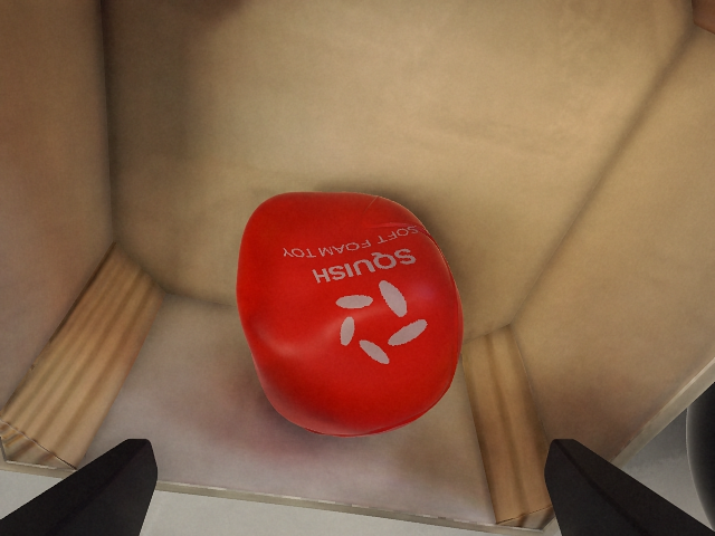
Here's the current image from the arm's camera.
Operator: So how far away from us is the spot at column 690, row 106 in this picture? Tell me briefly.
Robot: It's 104 millimeters away.
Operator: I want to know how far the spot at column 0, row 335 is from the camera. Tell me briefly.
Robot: 92 millimeters, roughly.
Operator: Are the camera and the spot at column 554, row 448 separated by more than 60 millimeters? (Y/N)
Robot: Y
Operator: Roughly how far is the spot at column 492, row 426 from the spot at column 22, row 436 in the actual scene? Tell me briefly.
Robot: Best guess: 113 millimeters.
